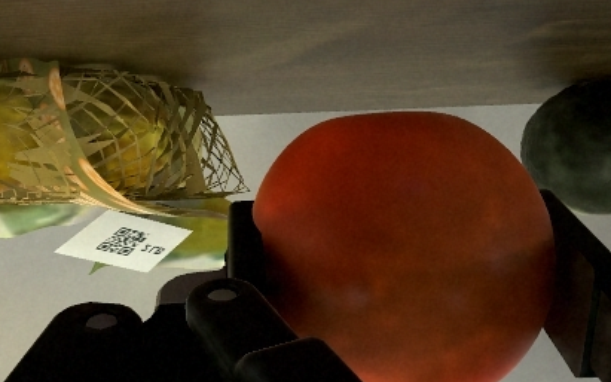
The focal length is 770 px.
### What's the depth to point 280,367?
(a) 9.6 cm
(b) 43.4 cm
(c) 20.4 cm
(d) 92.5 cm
(a)

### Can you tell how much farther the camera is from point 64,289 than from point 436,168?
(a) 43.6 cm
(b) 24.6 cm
(a)

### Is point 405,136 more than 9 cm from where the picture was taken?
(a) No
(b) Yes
(b)

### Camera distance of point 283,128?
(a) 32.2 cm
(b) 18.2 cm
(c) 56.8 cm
(c)

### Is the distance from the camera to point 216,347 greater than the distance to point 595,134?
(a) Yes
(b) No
(b)

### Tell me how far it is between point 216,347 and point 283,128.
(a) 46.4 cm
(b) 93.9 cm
(a)

